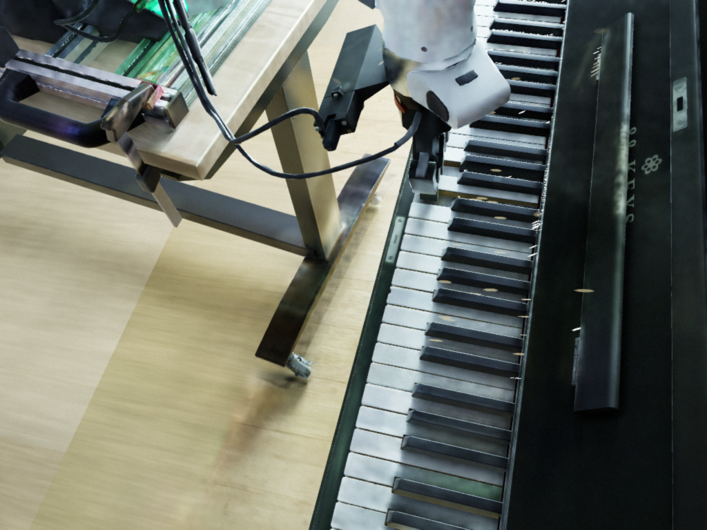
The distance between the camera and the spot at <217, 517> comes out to 4 ft.
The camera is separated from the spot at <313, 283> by 5 ft.
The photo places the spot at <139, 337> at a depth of 5 ft.
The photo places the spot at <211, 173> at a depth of 3 ft.
